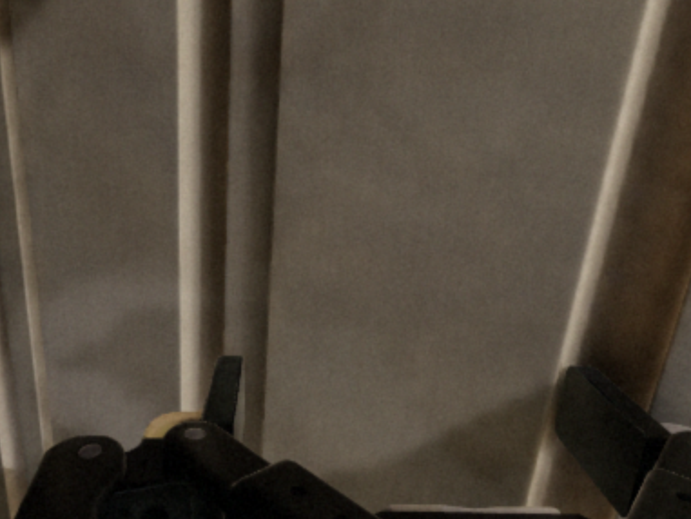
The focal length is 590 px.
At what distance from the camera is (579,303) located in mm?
158

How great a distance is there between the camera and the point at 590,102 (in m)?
0.14

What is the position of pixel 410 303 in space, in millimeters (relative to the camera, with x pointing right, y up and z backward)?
(18, -14, -175)

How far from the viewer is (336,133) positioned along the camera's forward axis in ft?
0.58

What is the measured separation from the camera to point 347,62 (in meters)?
0.17

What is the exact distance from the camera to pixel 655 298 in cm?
15.5

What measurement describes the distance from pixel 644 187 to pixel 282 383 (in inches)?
4.88

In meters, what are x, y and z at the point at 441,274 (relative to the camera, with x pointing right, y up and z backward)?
(0.025, -0.006, -0.169)

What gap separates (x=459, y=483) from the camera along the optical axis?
0.586 ft

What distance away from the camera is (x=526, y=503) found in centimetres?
17.0

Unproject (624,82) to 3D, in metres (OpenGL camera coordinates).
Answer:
(0.060, 0.037, -0.141)

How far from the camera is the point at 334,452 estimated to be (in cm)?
19.9

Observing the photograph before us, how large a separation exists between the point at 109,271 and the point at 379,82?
0.14 m

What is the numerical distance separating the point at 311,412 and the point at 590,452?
9.0cm

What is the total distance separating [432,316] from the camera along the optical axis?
173 millimetres
